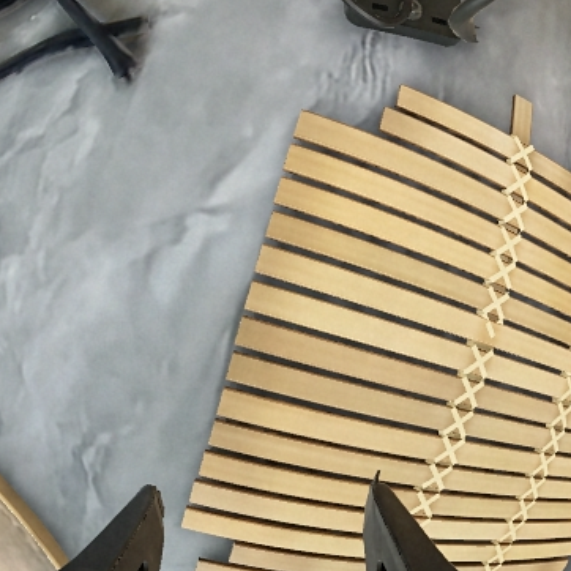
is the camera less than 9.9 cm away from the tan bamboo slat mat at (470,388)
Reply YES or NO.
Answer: NO
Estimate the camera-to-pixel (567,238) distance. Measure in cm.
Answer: approximately 20.5 cm
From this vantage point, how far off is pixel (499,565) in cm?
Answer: approximately 20.7 cm
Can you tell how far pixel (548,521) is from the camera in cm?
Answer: approximately 21.2 cm
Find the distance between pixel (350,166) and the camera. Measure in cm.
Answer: approximately 18.9 cm
